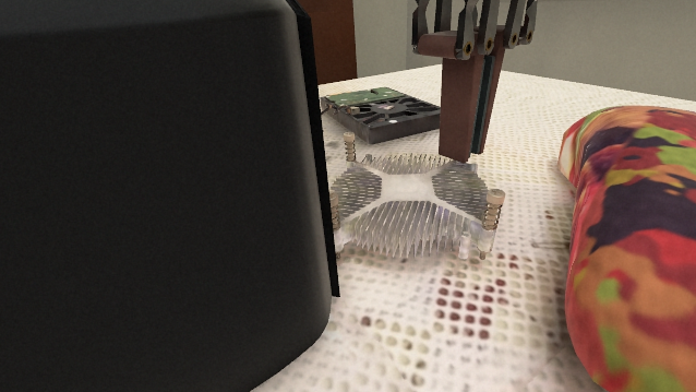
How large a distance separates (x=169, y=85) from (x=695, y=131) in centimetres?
21.5

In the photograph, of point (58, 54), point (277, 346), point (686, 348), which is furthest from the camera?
point (277, 346)

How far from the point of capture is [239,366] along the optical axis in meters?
0.108

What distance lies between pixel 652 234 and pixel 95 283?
0.490 ft

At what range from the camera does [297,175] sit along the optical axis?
0.095 meters

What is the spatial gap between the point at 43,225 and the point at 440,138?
185 mm

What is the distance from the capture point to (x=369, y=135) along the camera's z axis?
30.3 cm

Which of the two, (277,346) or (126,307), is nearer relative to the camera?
(126,307)

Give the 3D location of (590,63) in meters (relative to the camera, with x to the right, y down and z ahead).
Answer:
(1.203, -0.650, 1.452)

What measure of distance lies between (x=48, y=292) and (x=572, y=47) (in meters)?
2.041

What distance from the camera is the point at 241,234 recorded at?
0.087 meters

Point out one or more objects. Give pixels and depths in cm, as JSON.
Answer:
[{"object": "silver cpu heatsink", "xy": [457, 196], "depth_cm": 16.7}]

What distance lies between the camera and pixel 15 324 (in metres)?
0.068

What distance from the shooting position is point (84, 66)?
0.056m

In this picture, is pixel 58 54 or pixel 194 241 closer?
pixel 58 54

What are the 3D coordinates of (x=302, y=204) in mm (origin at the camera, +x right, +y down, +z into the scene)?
(-14, 3, 100)

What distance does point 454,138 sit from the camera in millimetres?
190

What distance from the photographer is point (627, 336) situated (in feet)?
0.269
